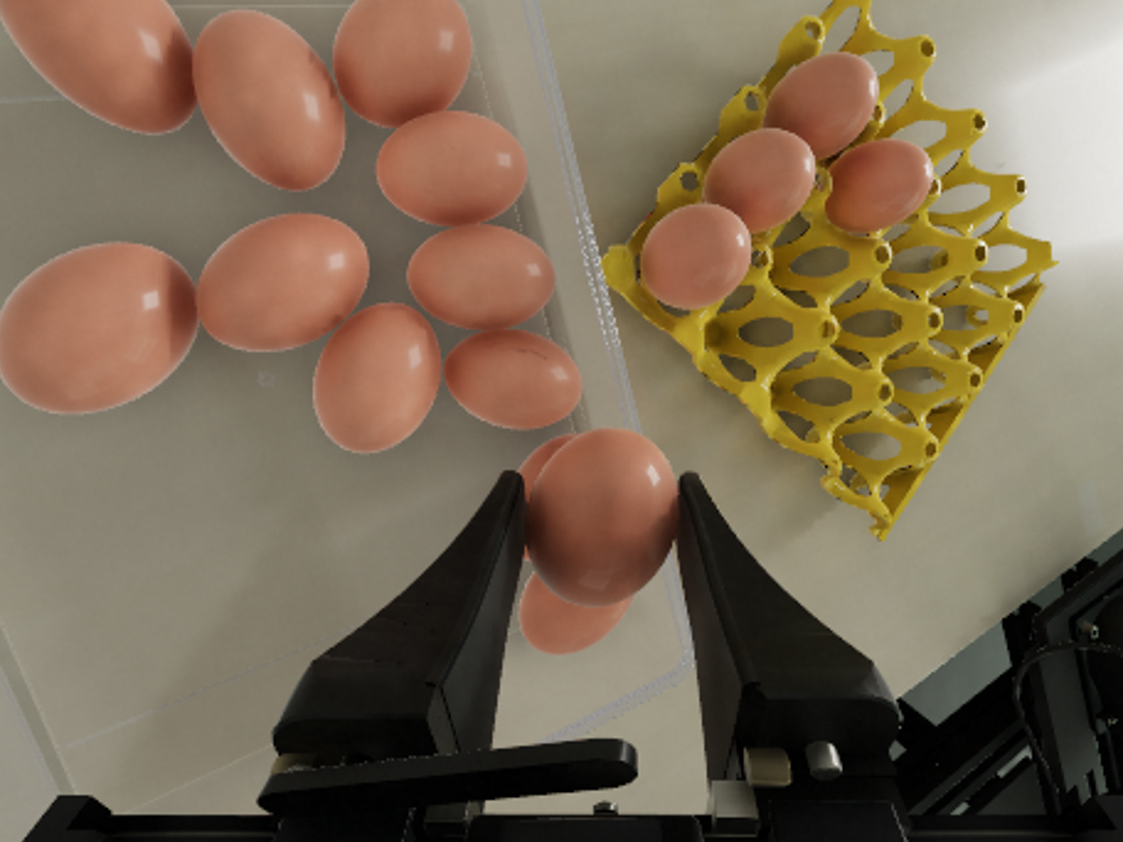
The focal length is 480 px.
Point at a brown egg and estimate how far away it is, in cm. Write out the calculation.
Pixel: (577, 535)
Edges: (602, 429), (602, 605)
Apparent span = 605 - 429 = 176 px
True span ≈ 4.6 cm
Distance from the camera = focal length · true span / apparent span = 480 · 4.6 / 176 = 12.5 cm
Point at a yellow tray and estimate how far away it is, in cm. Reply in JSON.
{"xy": [826, 434], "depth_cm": 24.5}
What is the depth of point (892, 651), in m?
0.32
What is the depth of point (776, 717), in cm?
7.2
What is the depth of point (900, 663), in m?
0.32
